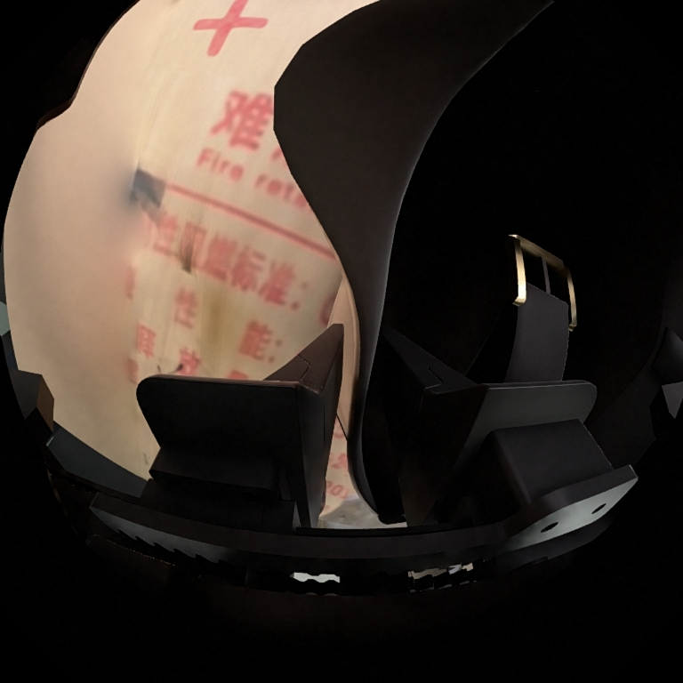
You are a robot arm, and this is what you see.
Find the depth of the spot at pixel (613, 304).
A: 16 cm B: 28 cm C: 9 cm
C
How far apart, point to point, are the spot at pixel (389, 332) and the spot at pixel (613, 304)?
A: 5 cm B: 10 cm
B
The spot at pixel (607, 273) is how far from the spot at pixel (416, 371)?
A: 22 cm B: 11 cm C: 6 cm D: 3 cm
B
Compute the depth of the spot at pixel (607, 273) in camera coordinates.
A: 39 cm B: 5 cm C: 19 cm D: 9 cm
D
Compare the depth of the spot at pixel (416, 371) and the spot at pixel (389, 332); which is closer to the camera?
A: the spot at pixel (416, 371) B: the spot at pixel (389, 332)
A
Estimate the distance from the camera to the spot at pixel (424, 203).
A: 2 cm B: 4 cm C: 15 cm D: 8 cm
C
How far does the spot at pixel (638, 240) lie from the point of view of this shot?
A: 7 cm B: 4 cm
A
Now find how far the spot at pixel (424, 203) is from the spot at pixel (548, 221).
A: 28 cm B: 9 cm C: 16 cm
B
